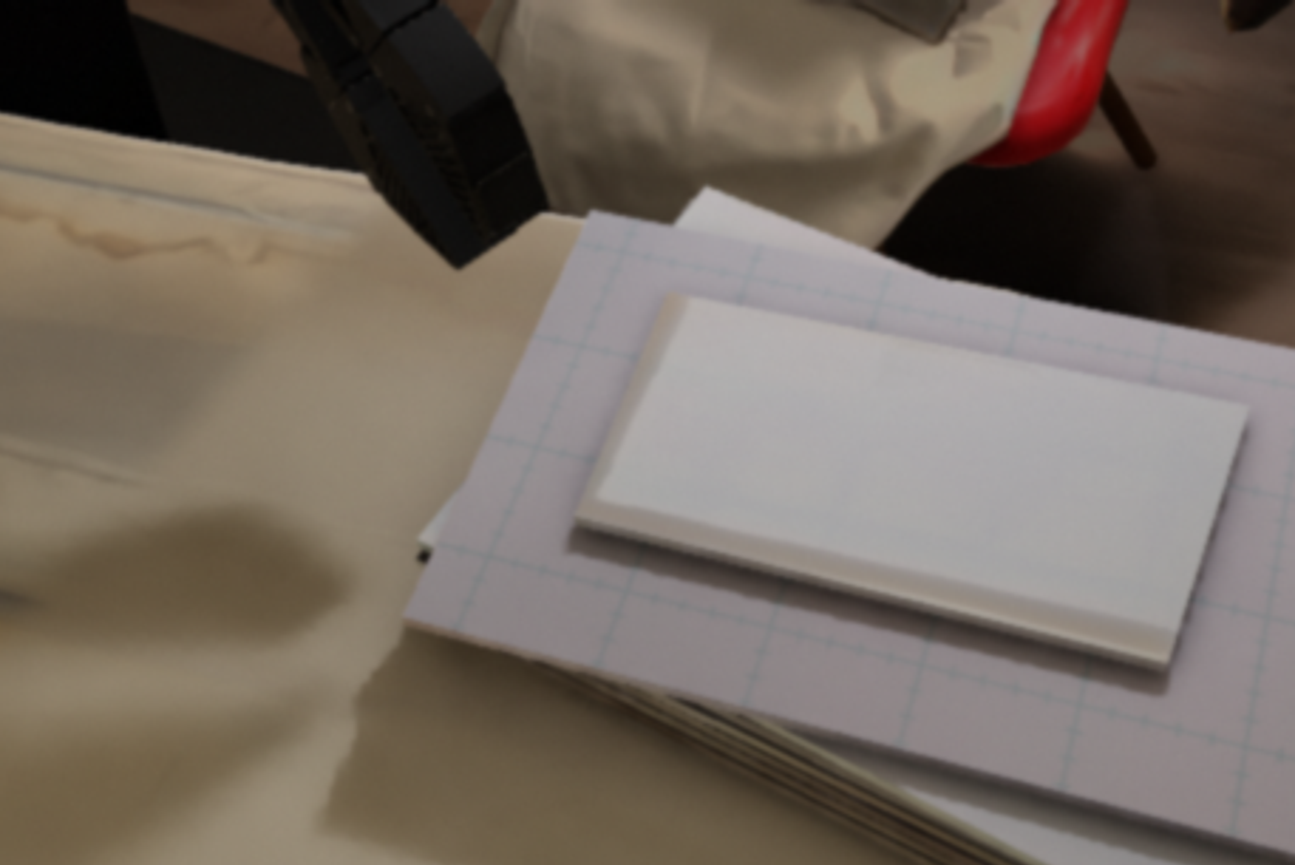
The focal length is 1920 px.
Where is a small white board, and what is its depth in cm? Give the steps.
Position in the image: (743, 392)
Endpoints: (626, 393), (1206, 539)
Apparent size = sqrt((1206 - 626)**2 + (539 - 393)**2) = 598 px
True size ~ 20.0 cm
Depth = focal length * true size / apparent size = 1920 * 20.0 / 598 = 64.2 cm
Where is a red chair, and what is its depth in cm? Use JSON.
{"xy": [1058, 66], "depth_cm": 121.4}
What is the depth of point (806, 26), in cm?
125.3
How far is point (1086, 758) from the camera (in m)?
0.589
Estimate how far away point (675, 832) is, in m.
0.642
